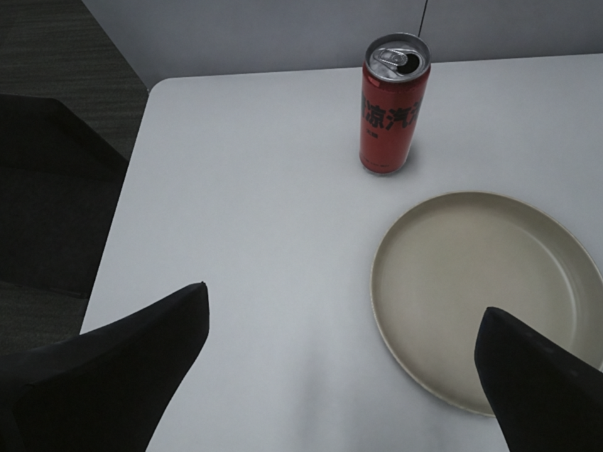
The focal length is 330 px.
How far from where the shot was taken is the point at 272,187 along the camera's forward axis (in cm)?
41.1

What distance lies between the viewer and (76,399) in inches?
2.58

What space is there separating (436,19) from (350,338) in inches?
15.44

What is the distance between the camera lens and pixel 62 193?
835 mm

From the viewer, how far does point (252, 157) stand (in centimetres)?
43.2

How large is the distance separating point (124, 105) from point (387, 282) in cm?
163.9

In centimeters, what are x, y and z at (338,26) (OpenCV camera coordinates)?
(4.7, -25.3, 41.8)

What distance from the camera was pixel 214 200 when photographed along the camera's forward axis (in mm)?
415

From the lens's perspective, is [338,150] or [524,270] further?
[338,150]

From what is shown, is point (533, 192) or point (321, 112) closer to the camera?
point (533, 192)

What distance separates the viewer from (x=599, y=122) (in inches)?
15.09

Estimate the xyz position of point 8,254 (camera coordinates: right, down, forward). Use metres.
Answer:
(-0.682, 0.067, 0.788)

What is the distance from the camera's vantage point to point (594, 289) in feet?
0.974

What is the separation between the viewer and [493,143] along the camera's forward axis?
0.392 meters

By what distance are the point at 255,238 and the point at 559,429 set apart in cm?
33.7

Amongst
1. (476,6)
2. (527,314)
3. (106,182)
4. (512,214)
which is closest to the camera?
(527,314)

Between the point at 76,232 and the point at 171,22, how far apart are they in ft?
1.897
